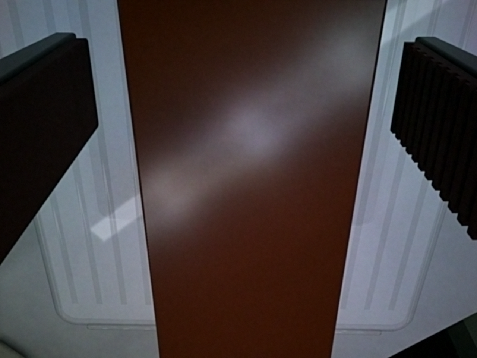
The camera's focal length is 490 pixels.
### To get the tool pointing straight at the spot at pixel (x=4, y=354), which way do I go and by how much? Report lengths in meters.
0.15 m left, then 0.21 m down

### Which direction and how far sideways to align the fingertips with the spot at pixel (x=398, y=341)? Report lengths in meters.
0.10 m right

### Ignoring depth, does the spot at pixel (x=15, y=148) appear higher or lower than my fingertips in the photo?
lower

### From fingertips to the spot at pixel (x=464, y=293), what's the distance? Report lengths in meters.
0.24 m

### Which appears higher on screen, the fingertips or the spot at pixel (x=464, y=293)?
the fingertips

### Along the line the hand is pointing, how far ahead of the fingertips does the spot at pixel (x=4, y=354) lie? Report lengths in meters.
0.11 m

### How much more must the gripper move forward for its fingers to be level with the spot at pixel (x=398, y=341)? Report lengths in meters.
0.12 m

